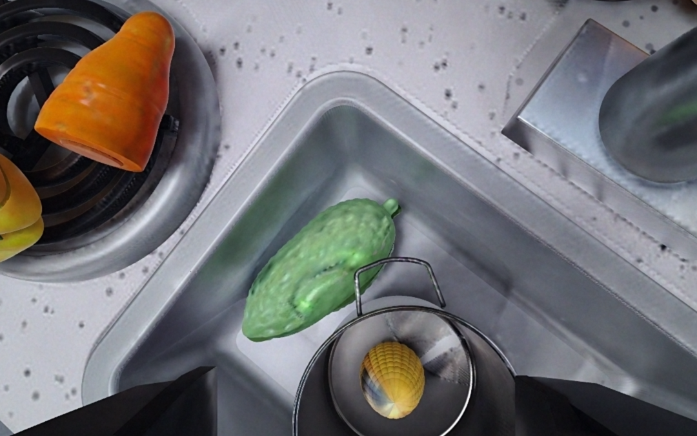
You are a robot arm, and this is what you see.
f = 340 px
Query: how about the yellow corn at (398, 364), is it farther than 80 mm from the camera
Result: yes
Query: How far does the camera sit from the orange carrot at (115, 102) in millimeters?
Result: about 112 mm
Query: Depth reading at the point at (135, 140) in millimeters?
Result: about 119 mm
Query: Which is the more distant of the point at (155, 104) and the point at (494, 236)?
Result: the point at (494, 236)
Query: What is the depth value of the point at (208, 234) in millimeters?
Result: about 150 mm
Query: The point at (360, 232) further away than the point at (235, 367)?
Result: no
Query: Checking: how far is the point at (38, 123) from my camera right now in millimeters?
Result: about 109 mm
Query: Please compute the straight-line distance between the point at (494, 236) and the orange carrot at (115, 102). [millimeters]
Result: about 162 mm
